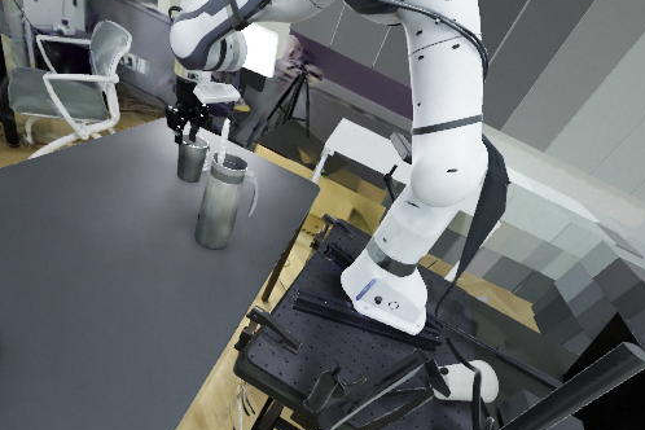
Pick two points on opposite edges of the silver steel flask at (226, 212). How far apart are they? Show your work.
Real size: about 23.8 cm
Opposite edges: (217, 249), (240, 156)
Apparent size = sqrt((240 - 217)^2 + (249 - 156)^2) = 96 px
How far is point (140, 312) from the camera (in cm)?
64.5
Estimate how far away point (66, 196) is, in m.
0.806
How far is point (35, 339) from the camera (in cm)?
54.0
